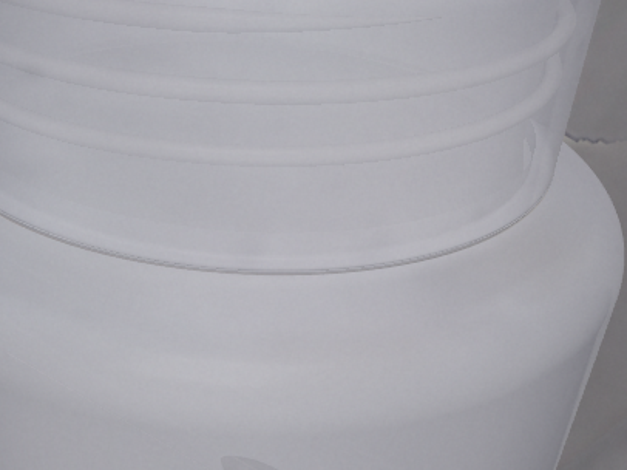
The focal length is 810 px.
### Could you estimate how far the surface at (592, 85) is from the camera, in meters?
Looks like 0.102 m.

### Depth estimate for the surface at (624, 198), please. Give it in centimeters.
About 10.9 cm from the camera.

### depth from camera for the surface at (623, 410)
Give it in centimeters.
Close to 12.5 cm.

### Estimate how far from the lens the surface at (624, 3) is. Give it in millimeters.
Somewhere near 97 mm.

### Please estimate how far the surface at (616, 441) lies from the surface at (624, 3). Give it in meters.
0.067 m

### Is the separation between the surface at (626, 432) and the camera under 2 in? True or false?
False.

